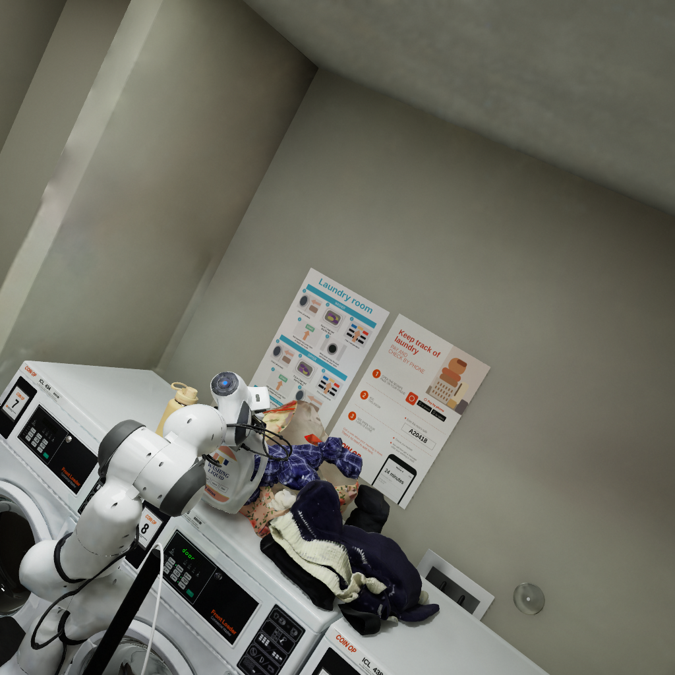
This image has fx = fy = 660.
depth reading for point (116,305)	2.6 m
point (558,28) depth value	1.3 m
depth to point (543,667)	2.2 m
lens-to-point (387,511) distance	2.2 m
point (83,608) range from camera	1.3 m
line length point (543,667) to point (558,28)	2.0 m
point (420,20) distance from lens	1.6 m
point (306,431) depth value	2.4 m
